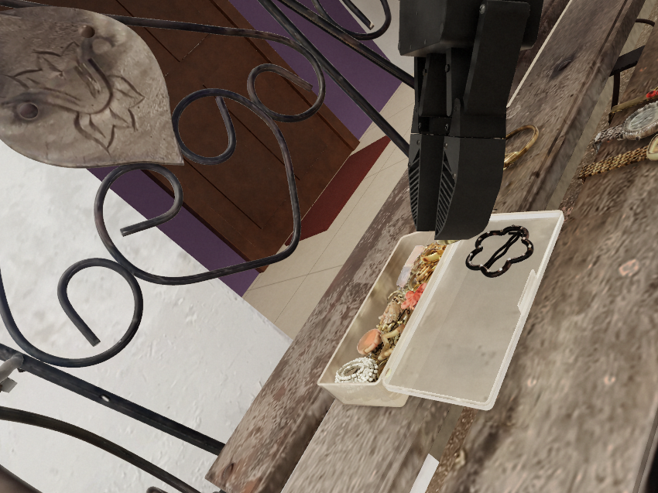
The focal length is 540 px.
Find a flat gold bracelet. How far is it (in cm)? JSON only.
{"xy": [654, 94], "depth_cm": 38.2}
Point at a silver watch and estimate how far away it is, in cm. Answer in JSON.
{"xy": [636, 131], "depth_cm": 36.1}
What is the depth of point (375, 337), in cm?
40.0
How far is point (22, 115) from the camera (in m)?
0.51
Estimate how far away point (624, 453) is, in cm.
22.3
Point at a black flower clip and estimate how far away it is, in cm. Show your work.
Location: (495, 232)
Edges: (469, 269), (528, 231)
Size in pixels = √((528 − 469)² + (269 − 231)²) = 70 px
True size ≈ 4.7 cm
Distance from the camera = focal length × true size ÷ size in pixels = 540 × 4.7 ÷ 70 = 36.3 cm
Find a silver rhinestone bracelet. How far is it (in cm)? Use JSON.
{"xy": [369, 374], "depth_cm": 36.8}
